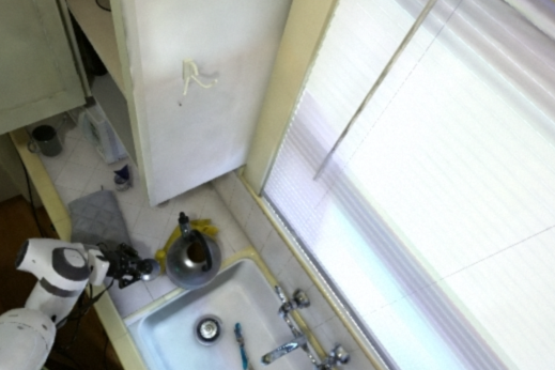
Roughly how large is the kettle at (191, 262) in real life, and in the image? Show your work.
Real size ≈ 19.9 cm
Opposite edges: (179, 287), (206, 234)
Size in the image = √((206 − 179)² + (287 − 234)²) = 59 px
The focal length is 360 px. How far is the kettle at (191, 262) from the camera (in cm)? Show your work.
Distance = focal length × real size ÷ size in the image = 360 × 19.9 ÷ 59 = 121.4 cm
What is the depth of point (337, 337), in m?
1.137
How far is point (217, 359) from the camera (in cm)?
133.9
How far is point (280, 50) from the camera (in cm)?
79.1
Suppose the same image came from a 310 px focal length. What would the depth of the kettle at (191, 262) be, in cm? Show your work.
Distance = focal length × real size ÷ size in the image = 310 × 19.9 ÷ 59 = 104.6 cm
